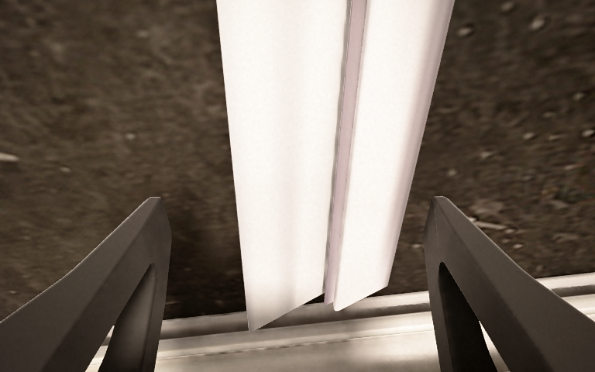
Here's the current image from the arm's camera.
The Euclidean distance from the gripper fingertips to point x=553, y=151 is 12.5 centimetres.
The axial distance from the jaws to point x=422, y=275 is 6.9 centimetres.
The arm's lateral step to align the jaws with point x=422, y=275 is 6.1 centimetres right.
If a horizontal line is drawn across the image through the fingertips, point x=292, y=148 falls above it.
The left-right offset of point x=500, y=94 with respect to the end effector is 7.0 centimetres right.
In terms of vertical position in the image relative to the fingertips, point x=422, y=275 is further down.
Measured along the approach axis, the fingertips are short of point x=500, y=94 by 6.8 centimetres.
